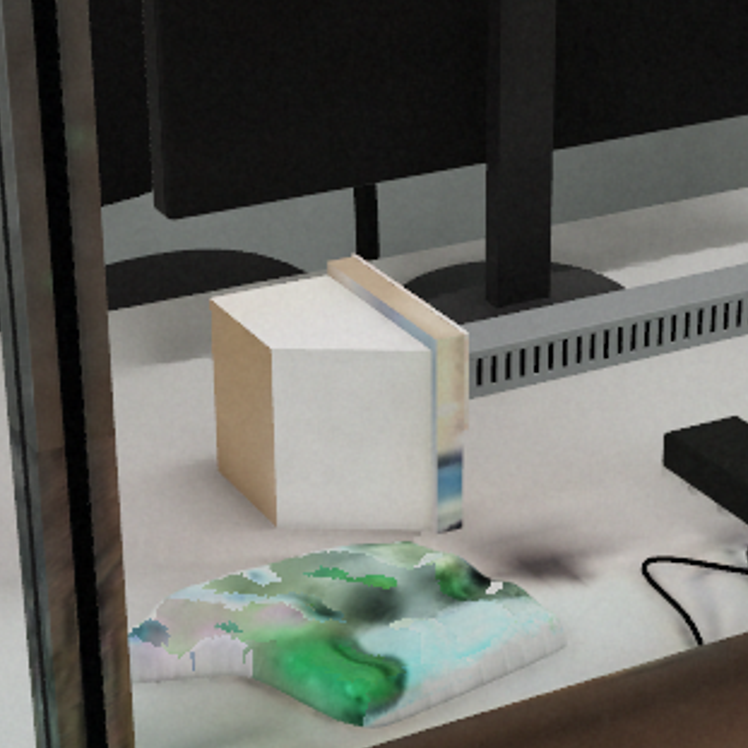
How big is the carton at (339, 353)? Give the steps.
Real size ~ 19.2 cm
Edge pixels: (339, 259), (339, 528)
Size in the image = 528 - 259 = 269 px
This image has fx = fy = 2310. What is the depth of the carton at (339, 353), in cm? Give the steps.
Distance = focal length * real size / size in the image = 2310 * 19.2 / 269 = 164.9 cm
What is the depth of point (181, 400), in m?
1.750
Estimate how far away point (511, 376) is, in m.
1.759
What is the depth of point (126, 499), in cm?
160.1
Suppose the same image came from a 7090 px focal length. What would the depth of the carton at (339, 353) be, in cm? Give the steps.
Distance = focal length * real size / size in the image = 7090 * 19.2 / 269 = 506.1 cm
